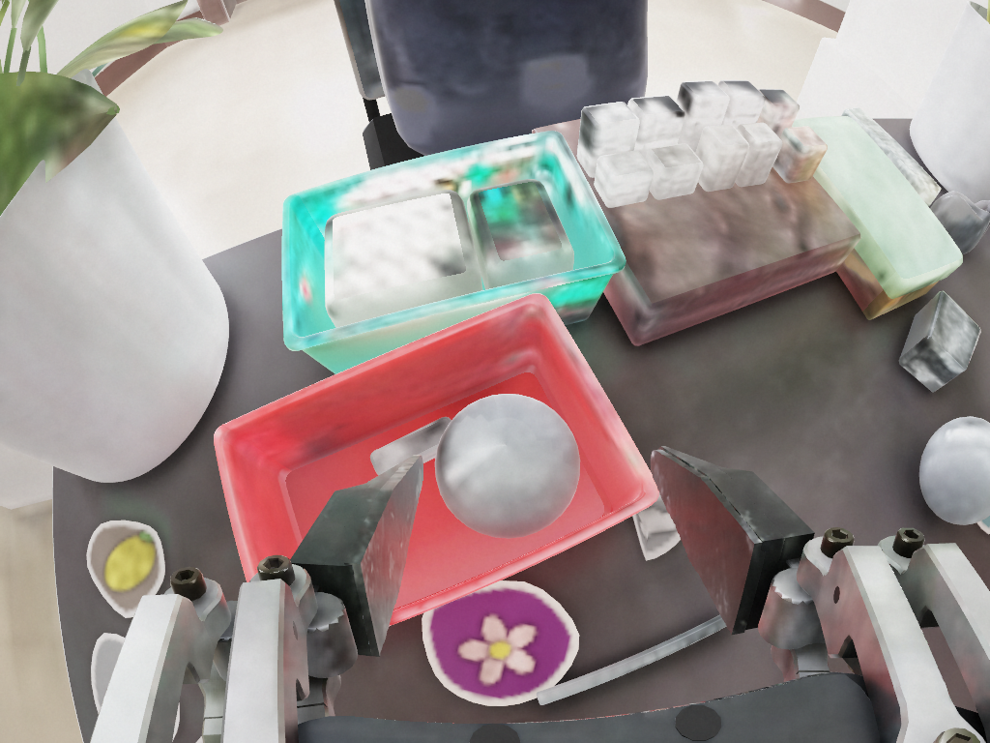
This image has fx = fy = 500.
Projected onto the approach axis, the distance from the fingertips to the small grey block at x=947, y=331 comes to 8.3 cm.
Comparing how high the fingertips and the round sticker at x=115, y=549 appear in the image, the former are higher.
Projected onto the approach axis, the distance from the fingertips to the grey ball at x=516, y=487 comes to 2.5 cm.
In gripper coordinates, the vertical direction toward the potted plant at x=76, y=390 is up.
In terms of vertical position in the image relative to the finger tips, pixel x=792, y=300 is further up.
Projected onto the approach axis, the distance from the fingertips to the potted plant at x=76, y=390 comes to 1.8 cm.
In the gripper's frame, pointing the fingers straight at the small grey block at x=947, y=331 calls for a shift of 24.8 cm right and 3.0 cm up.
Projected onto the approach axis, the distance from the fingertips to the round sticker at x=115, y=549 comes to 5.0 cm.
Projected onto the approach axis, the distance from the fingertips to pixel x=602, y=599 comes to 4.3 cm.
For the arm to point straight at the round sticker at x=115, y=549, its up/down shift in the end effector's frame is 8.5 cm down.
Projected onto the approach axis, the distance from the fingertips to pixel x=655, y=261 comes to 10.3 cm.
